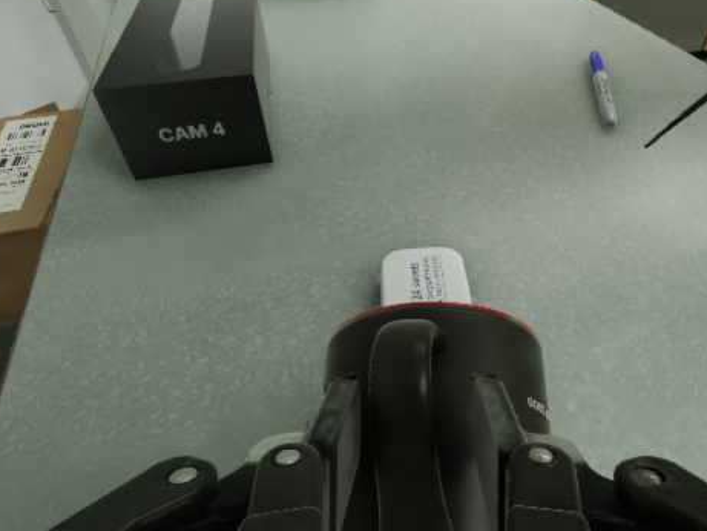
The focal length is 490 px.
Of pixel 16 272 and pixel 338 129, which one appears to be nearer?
pixel 338 129

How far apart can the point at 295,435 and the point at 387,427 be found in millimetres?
24

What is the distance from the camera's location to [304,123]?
0.422m

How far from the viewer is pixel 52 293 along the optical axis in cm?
31.7

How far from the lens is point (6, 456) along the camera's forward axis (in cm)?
25.5

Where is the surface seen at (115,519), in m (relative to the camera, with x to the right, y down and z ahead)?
(-0.036, 0.038, 0.088)

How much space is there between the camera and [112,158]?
40.7 cm

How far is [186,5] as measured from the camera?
1.397ft

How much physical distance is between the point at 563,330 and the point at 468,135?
19.5cm

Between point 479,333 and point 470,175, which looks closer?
point 479,333

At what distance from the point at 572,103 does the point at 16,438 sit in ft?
1.470

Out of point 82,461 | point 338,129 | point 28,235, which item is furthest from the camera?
point 28,235

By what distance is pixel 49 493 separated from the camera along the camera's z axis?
0.793ft

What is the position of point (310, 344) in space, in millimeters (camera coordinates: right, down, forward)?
(-20, 40, 275)

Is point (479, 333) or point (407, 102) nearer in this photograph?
point (479, 333)

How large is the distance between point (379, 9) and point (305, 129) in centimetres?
28.6

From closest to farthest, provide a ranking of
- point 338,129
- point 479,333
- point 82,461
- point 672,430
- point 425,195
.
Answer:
point 479,333
point 672,430
point 82,461
point 425,195
point 338,129

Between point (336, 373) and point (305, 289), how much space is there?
123 mm

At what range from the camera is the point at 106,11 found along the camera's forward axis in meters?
1.334

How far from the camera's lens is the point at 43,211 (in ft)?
2.077

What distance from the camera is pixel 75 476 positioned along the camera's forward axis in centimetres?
24.5

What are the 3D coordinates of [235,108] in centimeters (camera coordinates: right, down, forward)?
(-8.1, -11.3, 34.8)

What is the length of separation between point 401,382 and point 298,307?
0.168 m
